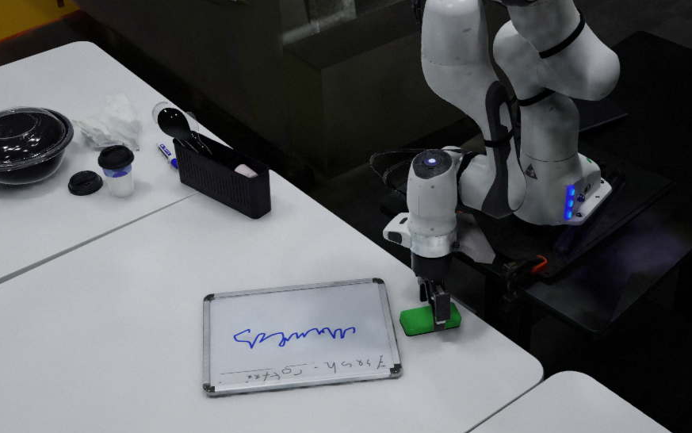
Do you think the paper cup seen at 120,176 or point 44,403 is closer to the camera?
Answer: point 44,403
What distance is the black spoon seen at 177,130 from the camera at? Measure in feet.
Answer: 7.7 feet
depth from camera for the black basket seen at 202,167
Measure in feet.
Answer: 7.8 feet
